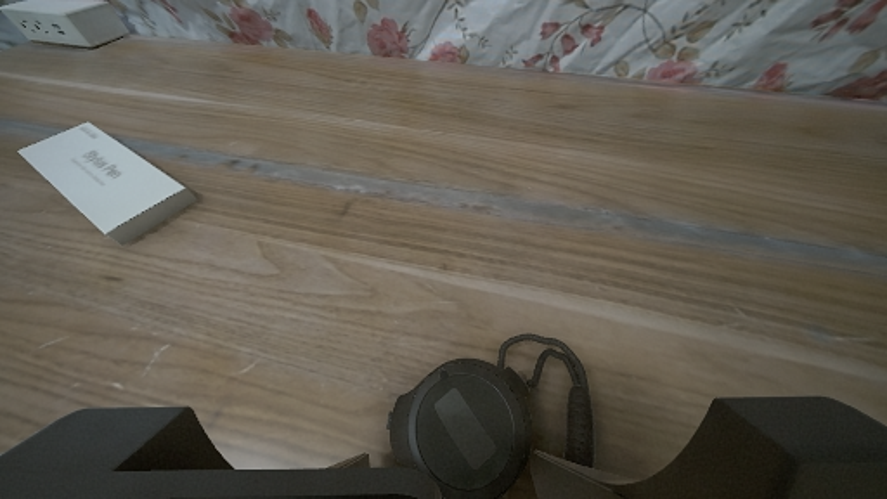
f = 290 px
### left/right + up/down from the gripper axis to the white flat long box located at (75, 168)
Left 0.332m and up 0.133m

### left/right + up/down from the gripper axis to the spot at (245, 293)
Left 0.140m and up 0.049m

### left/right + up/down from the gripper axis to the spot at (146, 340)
Left 0.189m and up 0.027m

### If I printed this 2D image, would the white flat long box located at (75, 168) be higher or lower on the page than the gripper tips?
Higher

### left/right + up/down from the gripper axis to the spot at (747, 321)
Right 0.187m and up 0.039m

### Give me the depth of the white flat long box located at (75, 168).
Approximately 0.261m

